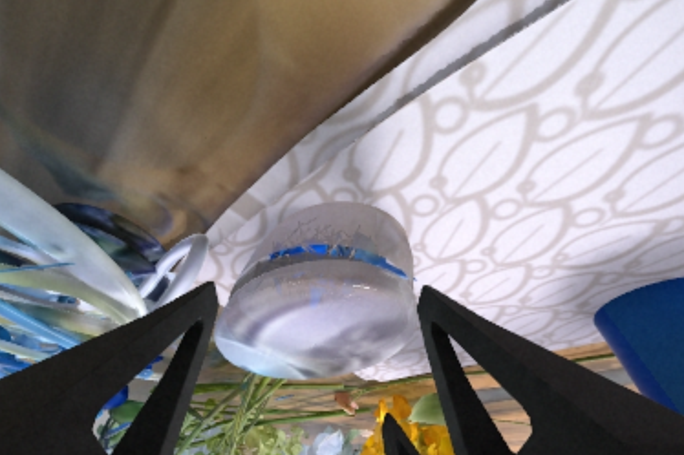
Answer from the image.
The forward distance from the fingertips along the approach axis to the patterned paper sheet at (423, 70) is 26 mm.
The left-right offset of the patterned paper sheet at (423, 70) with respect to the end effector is 39 mm to the right.
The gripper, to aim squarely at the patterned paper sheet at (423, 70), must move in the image up.
